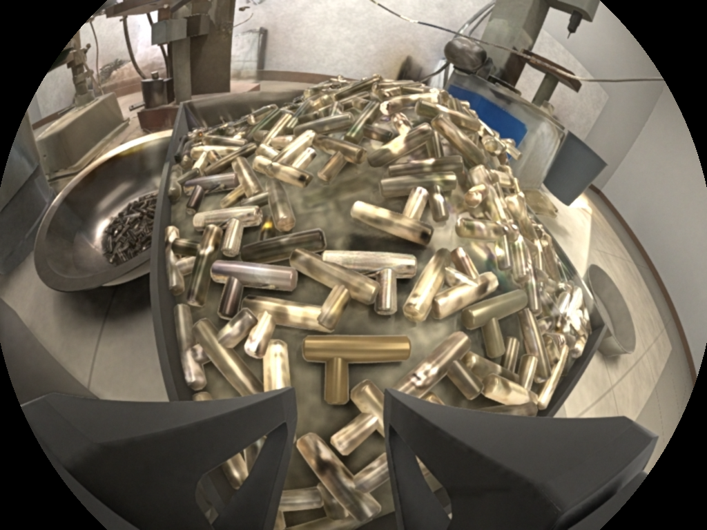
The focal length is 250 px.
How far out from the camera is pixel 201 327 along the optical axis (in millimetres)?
98

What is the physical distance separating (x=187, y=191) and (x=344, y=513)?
22.2cm

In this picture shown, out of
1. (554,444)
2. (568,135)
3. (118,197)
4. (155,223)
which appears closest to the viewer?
(554,444)

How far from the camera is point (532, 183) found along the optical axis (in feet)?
2.613

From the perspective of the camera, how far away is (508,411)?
9.3cm

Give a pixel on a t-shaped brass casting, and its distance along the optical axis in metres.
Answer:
(337, 348), 0.102 metres

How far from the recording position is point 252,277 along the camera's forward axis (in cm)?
11.8

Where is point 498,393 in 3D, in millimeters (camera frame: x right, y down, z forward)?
(69, 61, 93)

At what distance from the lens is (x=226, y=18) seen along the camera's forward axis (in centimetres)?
34.4

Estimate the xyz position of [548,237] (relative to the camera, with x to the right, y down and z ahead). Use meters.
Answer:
(0.167, -0.023, 0.168)

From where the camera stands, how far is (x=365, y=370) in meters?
0.109

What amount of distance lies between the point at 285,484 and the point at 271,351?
6.5 cm

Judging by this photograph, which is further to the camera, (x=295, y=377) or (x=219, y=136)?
(x=219, y=136)

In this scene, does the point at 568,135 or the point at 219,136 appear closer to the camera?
the point at 219,136

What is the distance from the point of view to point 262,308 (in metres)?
0.113

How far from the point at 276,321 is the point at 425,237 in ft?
0.285

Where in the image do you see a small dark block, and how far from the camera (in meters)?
(158, 91), 0.393 meters

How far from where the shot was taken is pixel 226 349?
9.9 centimetres

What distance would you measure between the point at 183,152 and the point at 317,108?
0.135m
